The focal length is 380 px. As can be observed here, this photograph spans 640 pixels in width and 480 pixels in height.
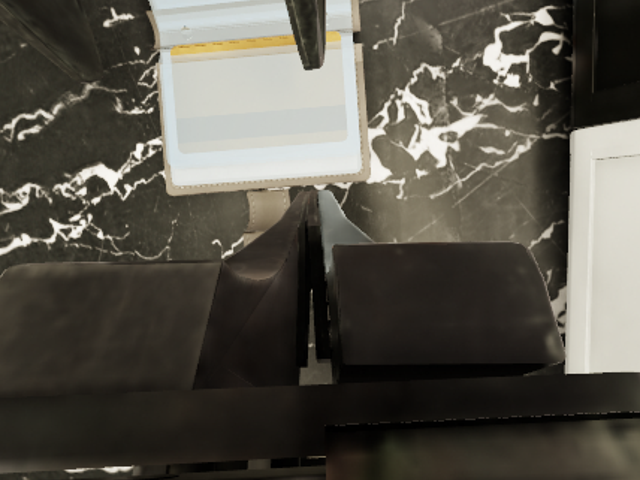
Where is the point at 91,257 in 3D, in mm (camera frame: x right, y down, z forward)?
(-118, 9, 209)

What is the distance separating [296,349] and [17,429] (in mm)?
87

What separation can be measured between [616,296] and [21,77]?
0.988 ft

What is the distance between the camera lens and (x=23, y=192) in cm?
21.2

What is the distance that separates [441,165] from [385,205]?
0.115 ft

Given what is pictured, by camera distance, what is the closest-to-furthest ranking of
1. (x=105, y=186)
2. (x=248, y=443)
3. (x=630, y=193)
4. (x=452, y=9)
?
(x=248, y=443)
(x=630, y=193)
(x=452, y=9)
(x=105, y=186)

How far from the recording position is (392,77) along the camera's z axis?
18.3 cm

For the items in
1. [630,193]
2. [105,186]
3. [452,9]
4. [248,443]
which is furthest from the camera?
[105,186]

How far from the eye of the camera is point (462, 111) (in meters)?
0.18

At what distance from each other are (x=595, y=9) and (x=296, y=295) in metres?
0.16

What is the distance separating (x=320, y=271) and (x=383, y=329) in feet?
0.26

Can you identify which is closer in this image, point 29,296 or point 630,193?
point 29,296

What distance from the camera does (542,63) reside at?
0.570 ft

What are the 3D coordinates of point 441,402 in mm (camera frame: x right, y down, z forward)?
(10, 13, 30)

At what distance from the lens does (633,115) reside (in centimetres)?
12.9

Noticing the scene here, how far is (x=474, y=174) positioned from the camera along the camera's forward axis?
0.595 ft

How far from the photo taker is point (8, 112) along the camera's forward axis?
0.21 m

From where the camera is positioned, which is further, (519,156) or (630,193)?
(519,156)

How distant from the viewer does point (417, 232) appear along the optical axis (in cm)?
18.7

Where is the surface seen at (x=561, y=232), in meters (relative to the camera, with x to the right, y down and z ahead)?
(0.121, -0.004, 0.178)

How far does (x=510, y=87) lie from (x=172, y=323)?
197 millimetres

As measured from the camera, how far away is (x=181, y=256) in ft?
0.67

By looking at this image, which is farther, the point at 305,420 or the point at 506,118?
the point at 506,118
